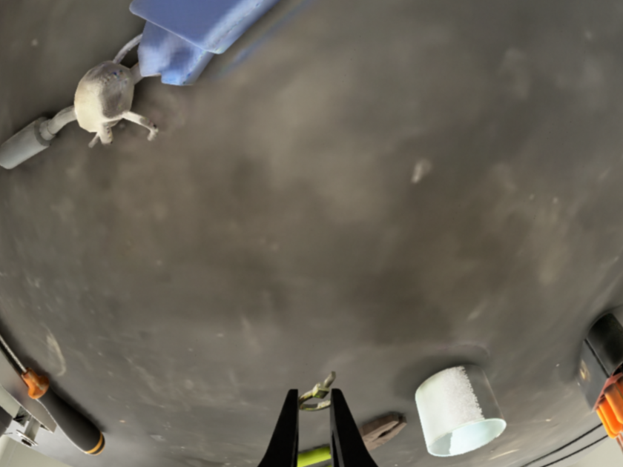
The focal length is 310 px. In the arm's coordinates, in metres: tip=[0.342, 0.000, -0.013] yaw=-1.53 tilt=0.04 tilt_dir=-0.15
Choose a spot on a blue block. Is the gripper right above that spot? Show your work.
Blue block: pixel (176, 50)
Spot straight below the gripper: (312, 320)
Error right in the image ≈ -0.041 m
Error up in the image ≈ 0.118 m
Image right, in the arm's axes = (cos(yaw), sin(yaw)) = (cos(-1.53), sin(-1.53)) = (0.041, -0.999)
Image up, in the arm's axes = (-sin(yaw), cos(yaw)) = (0.999, 0.041)
Move = error right * image right + error up * image up = -0.041 * (0.041, -0.999) + 0.118 * (0.999, 0.041) = (0.116, 0.046) m
New position = tip + move = (0.342, 0.000) + (0.116, 0.046) = (0.458, 0.046) m
Distance to move = sqrt(0.116^2 + 0.046^2) = 0.125 m
Lined up (within 0.02 m)? 0.125 >= 0.02, so no
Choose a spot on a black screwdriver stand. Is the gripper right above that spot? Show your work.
Black screwdriver stand: pixel (596, 366)
Spot straight below the gripper: (312, 320)
Error right in the image ≈ 0.214 m
Error up in the image ≈ -0.042 m
Image right, in the arm's axes = (cos(yaw), sin(yaw)) = (cos(-1.53), sin(-1.53)) = (0.041, -0.999)
Image up, in the arm's axes = (-sin(yaw), cos(yaw)) = (0.999, 0.041)
Move = error right * image right + error up * image up = 0.214 * (0.041, -0.999) + (-0.042) * (0.999, 0.041) = (-0.033, -0.216) m
New position = tip + move = (0.342, 0.000) + (-0.033, -0.216) = (0.309, -0.216) m
Distance to move = sqrt((-0.033)^2 + (-0.216)^2) = 0.219 m
Lined up (within 0.02 m)? 0.219 >= 0.02, so no
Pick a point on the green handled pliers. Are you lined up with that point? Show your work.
Green handled pliers: pixel (373, 439)
Spot straight below the gripper: (312, 320)
Error right in the image ≈ 0.047 m
Error up in the image ≈ -0.120 m
Image right, in the arm's axes = (cos(yaw), sin(yaw)) = (cos(-1.53), sin(-1.53)) = (0.041, -0.999)
Image up, in the arm's axes = (-sin(yaw), cos(yaw)) = (0.999, 0.041)
Move = error right * image right + error up * image up = 0.047 * (0.041, -0.999) + (-0.120) * (0.999, 0.041) = (-0.118, -0.052) m
New position = tip + move = (0.342, 0.000) + (-0.118, -0.052) = (0.224, -0.052) m
Distance to move = sqrt((-0.118)^2 + (-0.052)^2) = 0.129 m
Lined up (within 0.02 m)? 0.129 >= 0.02, so no
